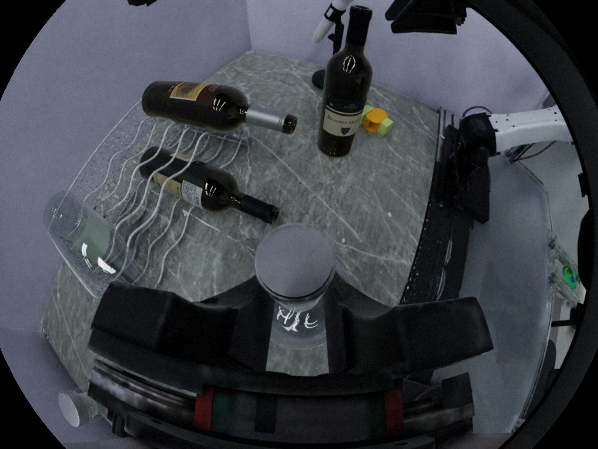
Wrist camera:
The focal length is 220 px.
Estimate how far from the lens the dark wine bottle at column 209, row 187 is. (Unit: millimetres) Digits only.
317
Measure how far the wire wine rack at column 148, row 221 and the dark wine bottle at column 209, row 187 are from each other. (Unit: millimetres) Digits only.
107
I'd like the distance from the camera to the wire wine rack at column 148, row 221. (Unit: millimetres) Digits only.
264
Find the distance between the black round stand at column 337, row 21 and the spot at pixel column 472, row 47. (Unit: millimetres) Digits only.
380
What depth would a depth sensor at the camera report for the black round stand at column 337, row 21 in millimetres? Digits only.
375
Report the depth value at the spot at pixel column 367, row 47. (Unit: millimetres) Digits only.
507
